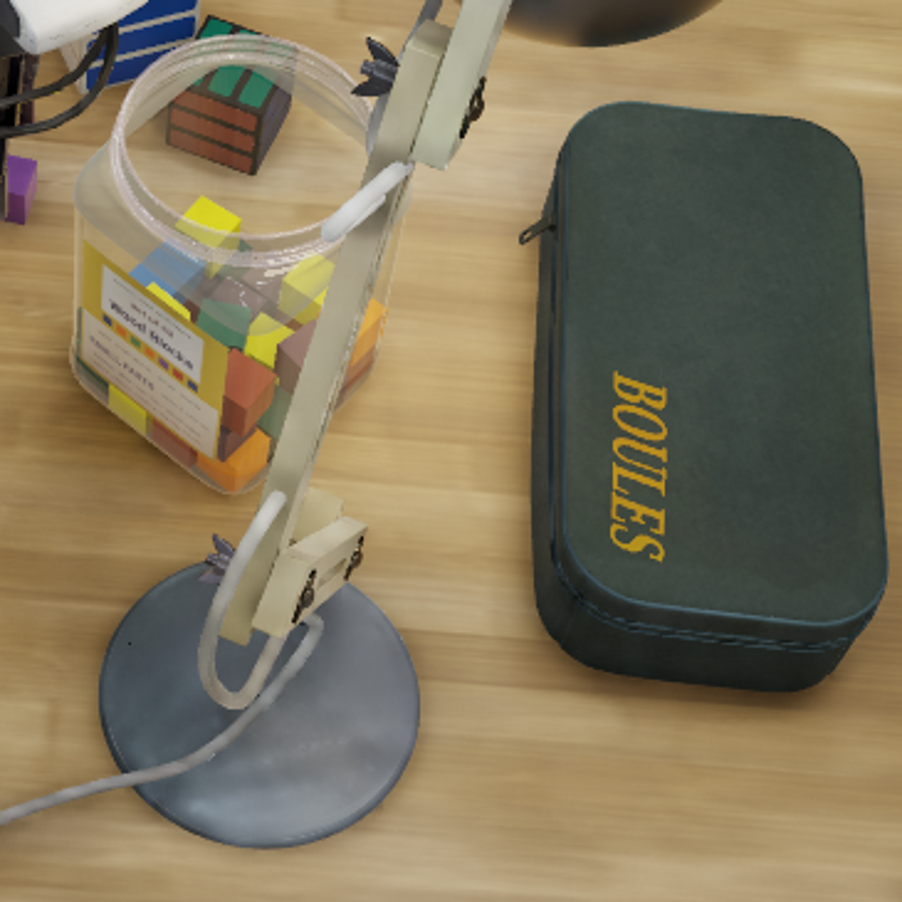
- How wide is the dark green case?
- about 6.5 inches
- camera to the dark green case distance pls
- about 44.3 inches
- Estimate how far from the lens the lamp cord is.
- about 39.5 inches
